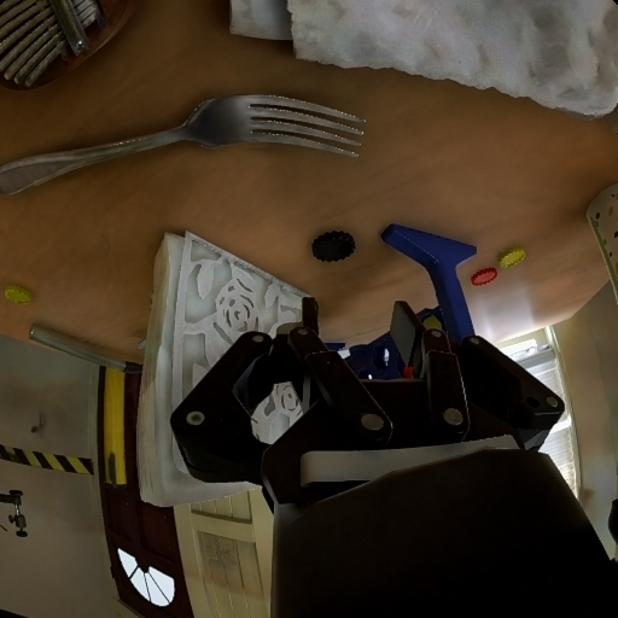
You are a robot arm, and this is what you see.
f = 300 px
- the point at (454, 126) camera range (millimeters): 123
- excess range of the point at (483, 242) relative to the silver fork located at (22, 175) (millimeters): 131
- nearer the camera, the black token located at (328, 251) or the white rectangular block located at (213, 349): white rectangular block
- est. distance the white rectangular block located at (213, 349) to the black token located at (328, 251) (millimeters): 108
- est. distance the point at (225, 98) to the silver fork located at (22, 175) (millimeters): 124
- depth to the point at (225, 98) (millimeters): 101
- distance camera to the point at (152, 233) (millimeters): 176
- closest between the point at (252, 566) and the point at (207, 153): point at (207, 153)
